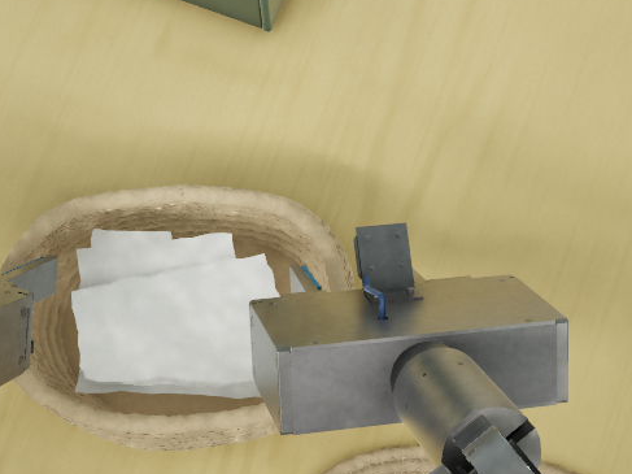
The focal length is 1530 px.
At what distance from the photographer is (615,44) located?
1.02 metres

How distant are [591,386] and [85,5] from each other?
0.42m

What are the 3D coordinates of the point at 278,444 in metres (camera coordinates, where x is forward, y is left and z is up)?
(0.966, 0.024, -0.131)

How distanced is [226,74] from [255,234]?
0.12 m

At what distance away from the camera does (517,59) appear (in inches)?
40.14

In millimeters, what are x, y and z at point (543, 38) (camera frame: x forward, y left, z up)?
(1022, -151, 132)

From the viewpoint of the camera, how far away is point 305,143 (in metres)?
1.01

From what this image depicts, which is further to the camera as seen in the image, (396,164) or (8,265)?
(396,164)

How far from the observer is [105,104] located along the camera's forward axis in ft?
3.33

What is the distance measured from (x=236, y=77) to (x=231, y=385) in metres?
0.21

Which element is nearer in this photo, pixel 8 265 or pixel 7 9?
pixel 8 265

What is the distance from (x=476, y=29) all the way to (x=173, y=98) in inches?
8.16

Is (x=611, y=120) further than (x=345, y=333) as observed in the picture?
Yes

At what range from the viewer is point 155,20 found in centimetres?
102.8

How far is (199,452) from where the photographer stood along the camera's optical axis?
96.5 centimetres

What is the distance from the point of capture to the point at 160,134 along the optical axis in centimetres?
101.0

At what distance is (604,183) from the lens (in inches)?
39.39
